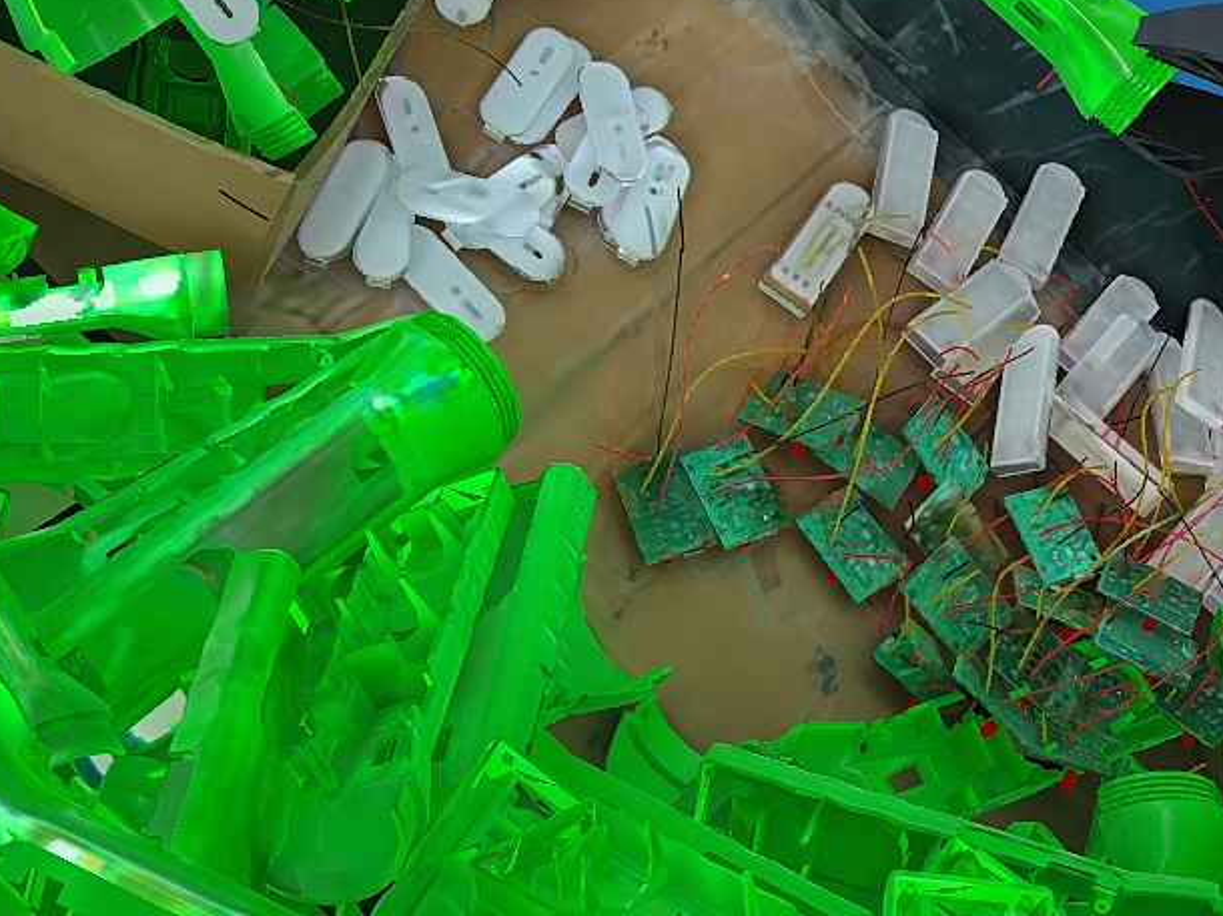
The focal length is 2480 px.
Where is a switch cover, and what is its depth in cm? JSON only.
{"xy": [476, 307], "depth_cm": 84.1}
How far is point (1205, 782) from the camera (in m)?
0.809
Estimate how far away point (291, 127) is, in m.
0.759
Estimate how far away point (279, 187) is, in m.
0.753
